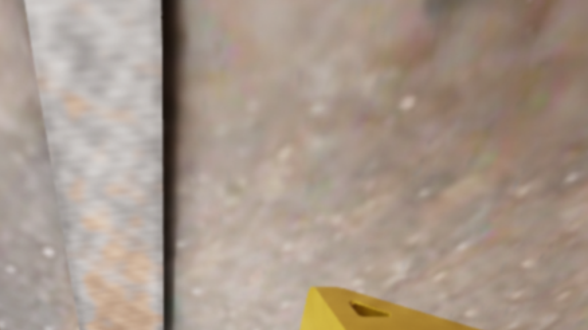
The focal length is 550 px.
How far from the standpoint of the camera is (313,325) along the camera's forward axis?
0.301 ft

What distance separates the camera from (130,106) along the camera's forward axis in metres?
0.113

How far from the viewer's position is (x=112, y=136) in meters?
0.116

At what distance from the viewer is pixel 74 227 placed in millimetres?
127

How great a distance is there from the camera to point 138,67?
0.109m

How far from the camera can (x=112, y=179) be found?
0.122 meters

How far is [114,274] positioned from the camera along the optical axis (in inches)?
5.43

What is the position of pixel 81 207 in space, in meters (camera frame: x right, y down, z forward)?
(-0.051, 0.010, 0.124)

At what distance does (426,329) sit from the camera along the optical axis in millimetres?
79
